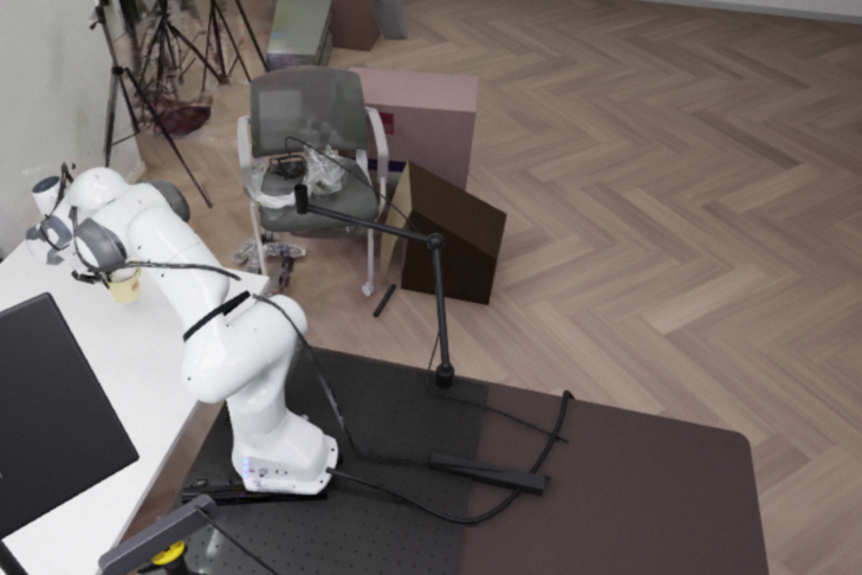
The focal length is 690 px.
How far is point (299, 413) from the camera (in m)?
1.604
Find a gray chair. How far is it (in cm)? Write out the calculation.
Location: (338, 112)
Endpoints: (237, 128), (384, 132)
Apparent size = sqrt((384 - 237)**2 + (132 - 128)**2) = 147 px
Physical size ~ 59.2 cm
Distance from the camera = focal length * physical size / apparent size = 690 * 59.2 / 147 = 277.9 cm
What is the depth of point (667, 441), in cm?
157.0
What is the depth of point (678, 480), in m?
1.499
